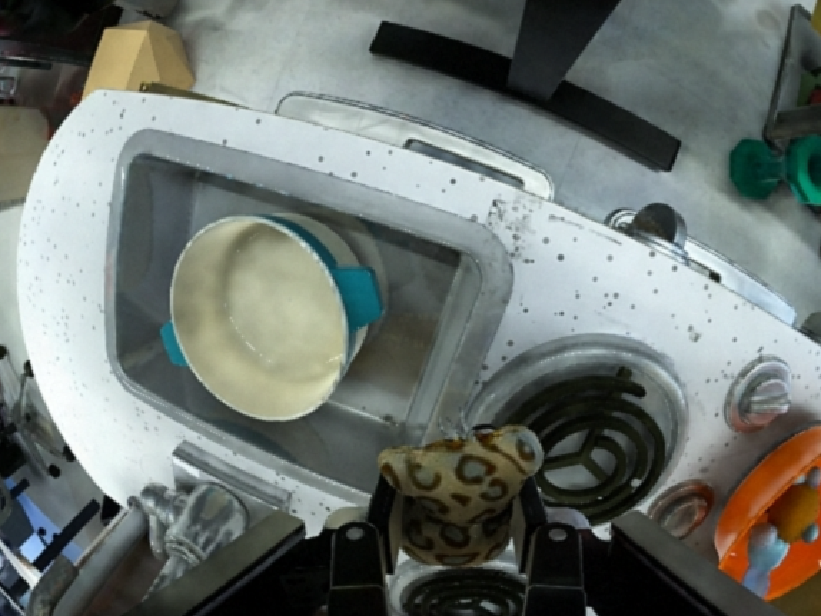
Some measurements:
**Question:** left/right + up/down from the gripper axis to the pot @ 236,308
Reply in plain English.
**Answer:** You'd move 16.2 cm left and 3.8 cm up.

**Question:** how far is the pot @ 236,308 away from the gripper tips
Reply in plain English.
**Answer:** roughly 21.5 cm

